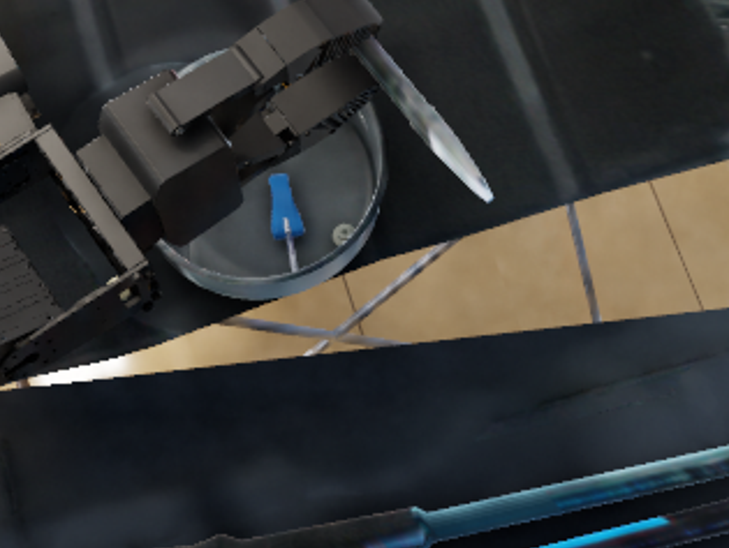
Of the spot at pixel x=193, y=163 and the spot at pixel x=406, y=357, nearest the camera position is the spot at pixel x=193, y=163.
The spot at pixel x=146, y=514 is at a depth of 1125 millimetres.
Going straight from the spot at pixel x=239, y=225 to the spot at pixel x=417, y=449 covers 181 millimetres.
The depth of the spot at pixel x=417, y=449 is 1134 millimetres.
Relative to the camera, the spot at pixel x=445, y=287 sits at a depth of 1659 millimetres.
